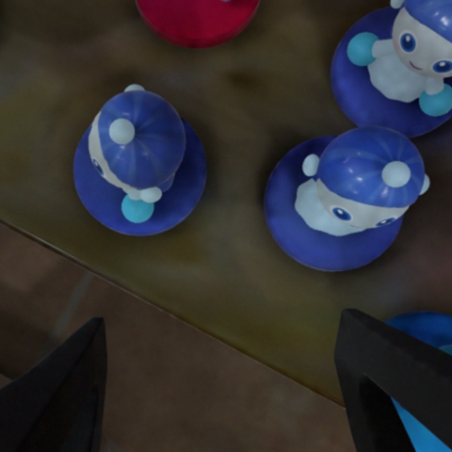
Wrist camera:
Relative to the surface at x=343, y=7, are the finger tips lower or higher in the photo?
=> lower
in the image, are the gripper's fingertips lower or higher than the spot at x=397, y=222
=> lower
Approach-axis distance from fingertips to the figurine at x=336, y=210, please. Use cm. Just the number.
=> 2.9
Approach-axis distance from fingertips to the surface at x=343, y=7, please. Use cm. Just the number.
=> 10.3
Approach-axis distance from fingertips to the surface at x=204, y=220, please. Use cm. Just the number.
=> 6.4
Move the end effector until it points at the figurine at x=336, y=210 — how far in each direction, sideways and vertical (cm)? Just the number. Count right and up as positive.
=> [+3.2, +1.8]
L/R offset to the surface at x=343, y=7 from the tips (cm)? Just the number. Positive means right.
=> +4.9
